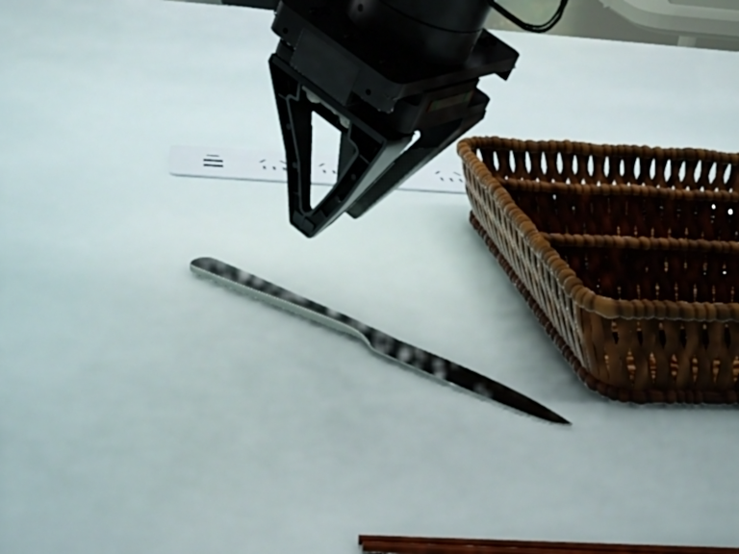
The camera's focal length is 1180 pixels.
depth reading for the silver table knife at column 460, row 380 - 52 cm
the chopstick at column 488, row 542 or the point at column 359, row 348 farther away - the point at column 359, row 348
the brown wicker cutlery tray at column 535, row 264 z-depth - 57 cm
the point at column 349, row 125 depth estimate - 47 cm
